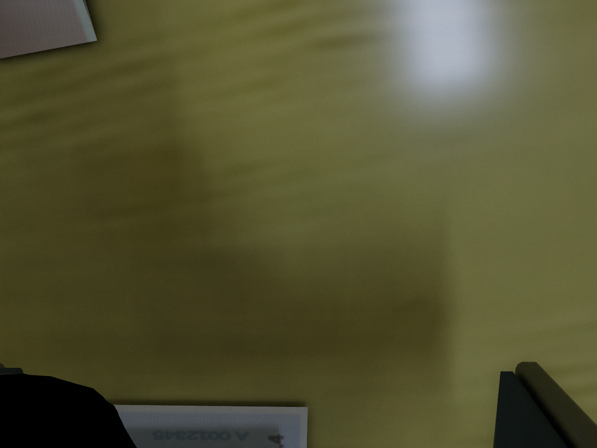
Quick one: depth of the spot at pixel (448,34)? Use centimeters. Digits only. Answer: 11.8
Can you tell how far the spot at pixel (212,131) is from the camera? Use centimeters. Digits only. Answer: 12.5
how far away is the spot at pixel (8,177) from the camera in this shot
Use centimeters. Digits only. Answer: 12.8
For the log: distance between the spot at pixel (504,263) and the spot at pixel (479,389)? Use centimeters. Digits only. Answer: 3.5
Measure how far the spot at pixel (8,177) and the spot at pixel (212,131) are from each other. Use centimeters. Digits only. Answer: 4.7
